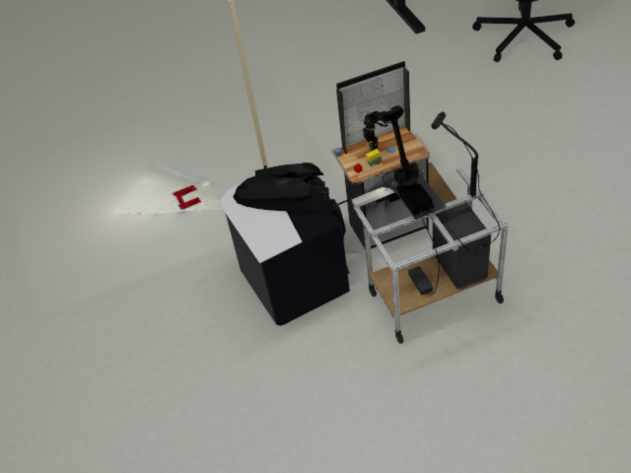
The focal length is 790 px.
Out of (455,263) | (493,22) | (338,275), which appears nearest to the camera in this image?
(455,263)

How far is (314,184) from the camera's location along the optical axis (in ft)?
12.01

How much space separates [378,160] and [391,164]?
67 mm

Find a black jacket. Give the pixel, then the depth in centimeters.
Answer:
(286, 188), 365.2 centimeters

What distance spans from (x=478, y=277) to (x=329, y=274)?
2.255ft

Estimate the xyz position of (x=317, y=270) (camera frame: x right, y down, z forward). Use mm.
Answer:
(11, 157, 3668)

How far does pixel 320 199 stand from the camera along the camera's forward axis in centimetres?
359.5

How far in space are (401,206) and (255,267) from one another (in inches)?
31.60

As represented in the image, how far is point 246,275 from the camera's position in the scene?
12.963 feet

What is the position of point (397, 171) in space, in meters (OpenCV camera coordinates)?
(0.357, -0.280, 3.437)

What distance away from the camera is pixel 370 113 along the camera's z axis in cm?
356.6

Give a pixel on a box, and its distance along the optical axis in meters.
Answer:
(297,251), 3.507 meters

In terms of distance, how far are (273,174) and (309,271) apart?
489 millimetres

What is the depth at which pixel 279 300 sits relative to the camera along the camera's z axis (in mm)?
3668

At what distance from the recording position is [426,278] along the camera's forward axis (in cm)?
363.9

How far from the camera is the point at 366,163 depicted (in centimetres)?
371.2

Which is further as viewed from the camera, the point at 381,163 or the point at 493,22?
the point at 493,22

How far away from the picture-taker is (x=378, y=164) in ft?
12.13

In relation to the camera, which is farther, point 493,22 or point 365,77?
point 493,22
